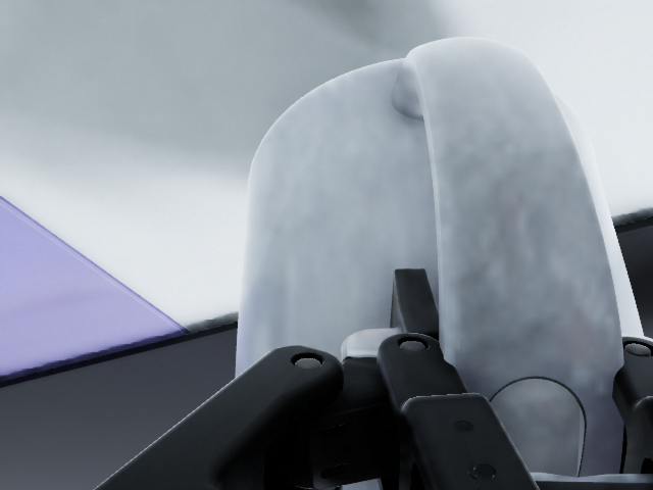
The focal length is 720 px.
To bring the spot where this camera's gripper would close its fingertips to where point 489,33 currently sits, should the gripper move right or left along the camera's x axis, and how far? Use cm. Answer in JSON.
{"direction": "right", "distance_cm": 3.0}

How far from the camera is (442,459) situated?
0.088 meters

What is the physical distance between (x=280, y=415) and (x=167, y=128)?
0.247 meters

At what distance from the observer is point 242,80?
0.307 meters

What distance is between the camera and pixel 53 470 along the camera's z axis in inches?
26.18

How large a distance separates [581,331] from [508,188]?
27 millimetres

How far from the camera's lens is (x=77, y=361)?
0.510 metres

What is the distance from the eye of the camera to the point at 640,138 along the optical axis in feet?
1.100

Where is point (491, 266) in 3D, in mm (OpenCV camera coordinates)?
(27, 4, 119)

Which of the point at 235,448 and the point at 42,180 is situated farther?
the point at 42,180

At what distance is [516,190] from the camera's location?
0.411ft

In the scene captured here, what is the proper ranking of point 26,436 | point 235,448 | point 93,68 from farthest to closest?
point 26,436
point 93,68
point 235,448

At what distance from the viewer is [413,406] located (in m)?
0.099

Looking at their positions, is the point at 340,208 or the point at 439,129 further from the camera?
the point at 340,208

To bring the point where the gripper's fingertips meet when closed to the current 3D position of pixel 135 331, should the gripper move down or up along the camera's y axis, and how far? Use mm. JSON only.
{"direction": "down", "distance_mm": 42}

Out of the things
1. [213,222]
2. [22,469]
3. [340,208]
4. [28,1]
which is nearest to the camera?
[340,208]

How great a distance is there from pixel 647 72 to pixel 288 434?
257mm

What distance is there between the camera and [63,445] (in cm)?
61.5

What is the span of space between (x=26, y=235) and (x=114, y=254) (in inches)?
1.89

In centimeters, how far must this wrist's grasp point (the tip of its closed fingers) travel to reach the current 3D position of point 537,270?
5.2

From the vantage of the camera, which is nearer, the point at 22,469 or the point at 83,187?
the point at 83,187

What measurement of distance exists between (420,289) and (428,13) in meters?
0.163

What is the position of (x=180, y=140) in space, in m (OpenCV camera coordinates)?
(-0.069, -0.049, 0.336)

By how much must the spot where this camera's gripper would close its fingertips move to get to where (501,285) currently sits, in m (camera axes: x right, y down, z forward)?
(-0.006, -0.008, -0.051)

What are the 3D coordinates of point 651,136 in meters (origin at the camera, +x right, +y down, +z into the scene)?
(0.151, -0.051, 0.334)

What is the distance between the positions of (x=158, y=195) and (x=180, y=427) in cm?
28.0

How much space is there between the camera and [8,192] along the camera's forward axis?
1.202 feet
